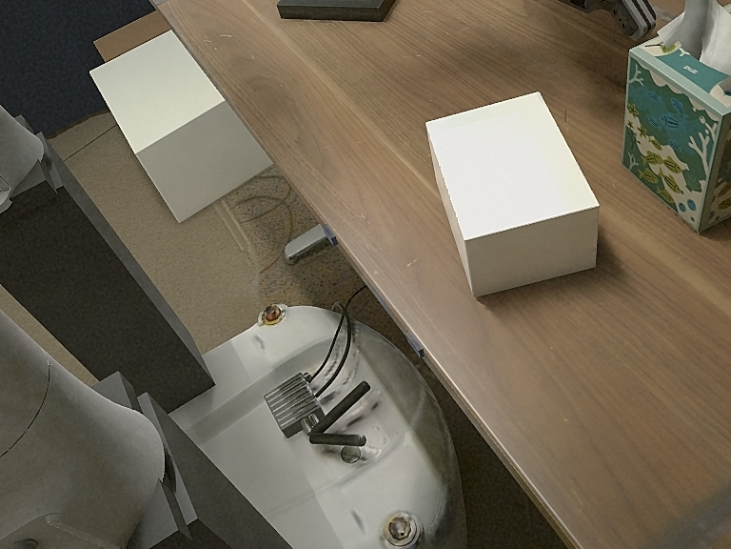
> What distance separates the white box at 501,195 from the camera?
From the lens, the white box at 501,195 is about 578 millimeters away.
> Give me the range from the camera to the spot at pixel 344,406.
Looking through the camera, the spot at pixel 344,406 is about 1128 millimeters away.
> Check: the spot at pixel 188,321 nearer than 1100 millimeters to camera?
no
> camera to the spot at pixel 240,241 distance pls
The camera sees the spot at pixel 240,241 at a depth of 1991 millimeters.
